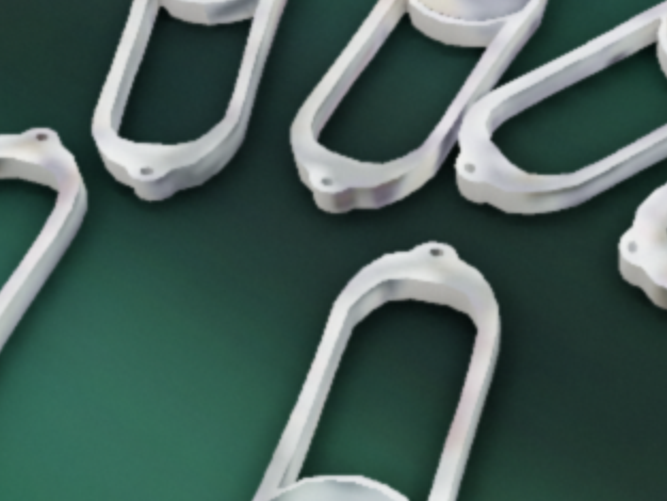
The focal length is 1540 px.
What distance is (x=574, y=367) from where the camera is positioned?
48.3 centimetres

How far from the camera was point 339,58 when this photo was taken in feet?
1.87

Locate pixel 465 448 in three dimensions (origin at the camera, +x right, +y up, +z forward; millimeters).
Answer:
(40, -60, 462)

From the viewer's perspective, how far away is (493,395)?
48.1 centimetres

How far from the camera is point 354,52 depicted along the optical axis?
0.57 meters

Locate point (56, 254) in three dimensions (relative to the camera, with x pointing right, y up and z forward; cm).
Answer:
(-9.5, -0.1, 53.8)

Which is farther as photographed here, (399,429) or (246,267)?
(246,267)

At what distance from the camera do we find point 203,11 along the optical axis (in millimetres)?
601

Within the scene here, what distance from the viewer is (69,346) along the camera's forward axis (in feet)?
1.70

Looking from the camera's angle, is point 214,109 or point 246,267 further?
point 214,109

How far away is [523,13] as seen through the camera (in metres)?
0.57

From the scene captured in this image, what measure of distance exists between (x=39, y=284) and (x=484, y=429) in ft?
0.54

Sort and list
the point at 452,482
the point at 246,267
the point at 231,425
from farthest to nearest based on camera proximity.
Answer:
the point at 246,267 → the point at 231,425 → the point at 452,482

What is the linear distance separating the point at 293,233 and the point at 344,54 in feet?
0.25

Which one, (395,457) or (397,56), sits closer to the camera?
(395,457)

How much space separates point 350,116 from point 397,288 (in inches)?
3.49

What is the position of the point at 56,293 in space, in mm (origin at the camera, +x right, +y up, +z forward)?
(-94, -14, 532)

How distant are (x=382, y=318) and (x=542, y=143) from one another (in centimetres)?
9.2

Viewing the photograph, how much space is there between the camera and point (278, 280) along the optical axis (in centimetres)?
52.2

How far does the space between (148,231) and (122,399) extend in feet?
0.23

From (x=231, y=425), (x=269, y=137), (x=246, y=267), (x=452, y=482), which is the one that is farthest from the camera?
(x=269, y=137)

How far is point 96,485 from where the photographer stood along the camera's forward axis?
482 millimetres

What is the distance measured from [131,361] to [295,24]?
16.2 cm
